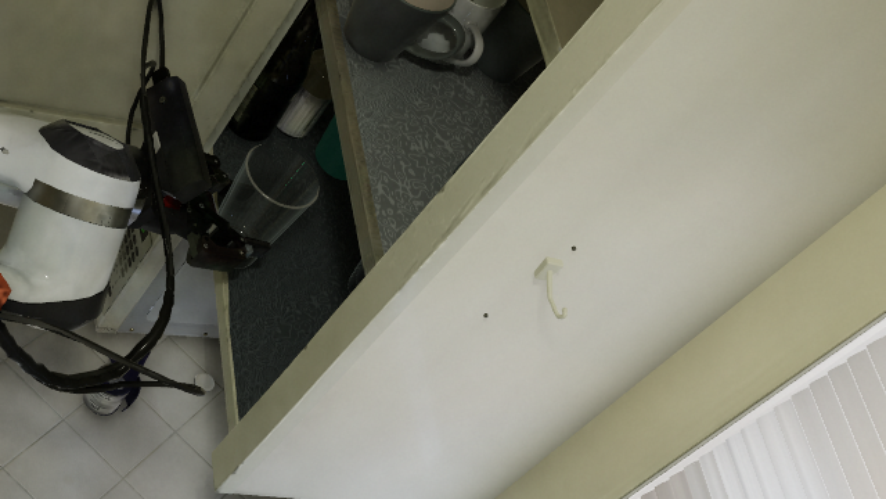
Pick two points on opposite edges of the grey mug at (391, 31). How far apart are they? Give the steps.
Actual span ≈ 13.1 cm
Edges: (343, 31), (464, 31)
Span in pixels = 464 - 343 = 121 px
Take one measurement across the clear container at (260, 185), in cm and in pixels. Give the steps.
Actual span ≈ 8.0 cm
Edges: (241, 166), (294, 220)
Span in pixels = sqrt((294 - 241)^2 + (220 - 166)^2) = 76 px
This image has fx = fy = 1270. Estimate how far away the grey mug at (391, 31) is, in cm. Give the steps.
Depth = focal length * actual span / span in pixels = 1270 * 13.1 / 121 = 137.5 cm
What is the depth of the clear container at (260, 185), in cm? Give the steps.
Depth = focal length * actual span / span in pixels = 1270 * 8.0 / 76 = 133.7 cm
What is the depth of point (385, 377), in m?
1.176
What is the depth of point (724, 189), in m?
1.030
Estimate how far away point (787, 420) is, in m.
1.130
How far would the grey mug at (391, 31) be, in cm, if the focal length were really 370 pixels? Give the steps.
Depth = focal length * actual span / span in pixels = 370 * 13.1 / 121 = 40.1 cm
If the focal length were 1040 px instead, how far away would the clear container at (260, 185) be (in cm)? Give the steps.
Depth = focal length * actual span / span in pixels = 1040 * 8.0 / 76 = 109.5 cm
